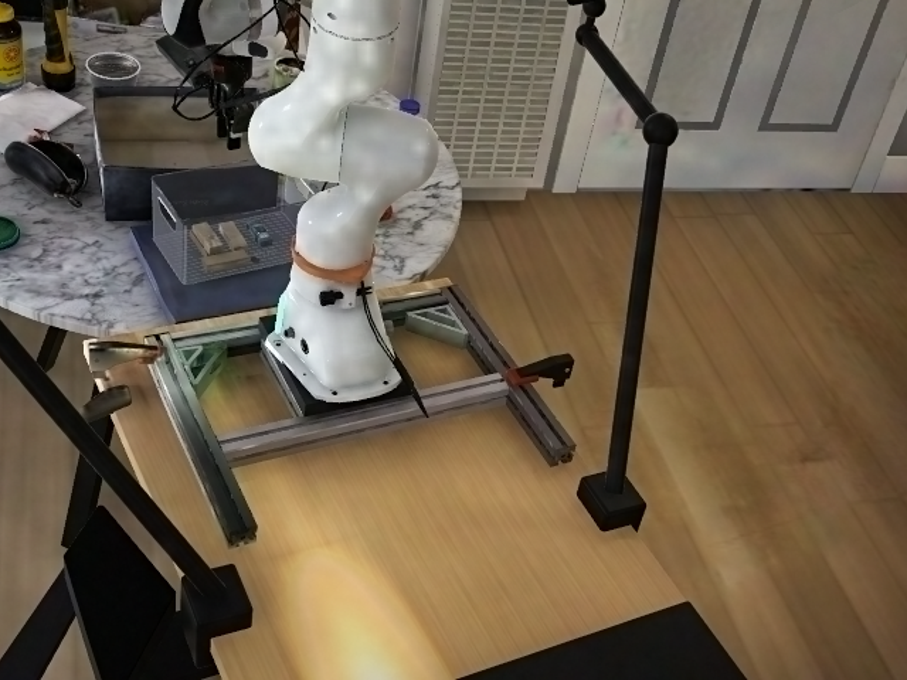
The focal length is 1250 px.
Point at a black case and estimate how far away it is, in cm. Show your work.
Position in the image: (40, 163)
Endpoints: (13, 141), (84, 187)
Apparent size = √((84 - 13)² + (187 - 141)²) = 85 px
Real size ≈ 14.8 cm
Depth = focal length × real size / apparent size = 1250 × 14.8 / 85 = 217.6 cm
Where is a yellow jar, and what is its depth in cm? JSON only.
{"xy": [4, 55], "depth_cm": 243.9}
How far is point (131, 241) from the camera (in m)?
2.180
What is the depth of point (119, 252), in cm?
216.0
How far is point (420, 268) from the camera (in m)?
2.268
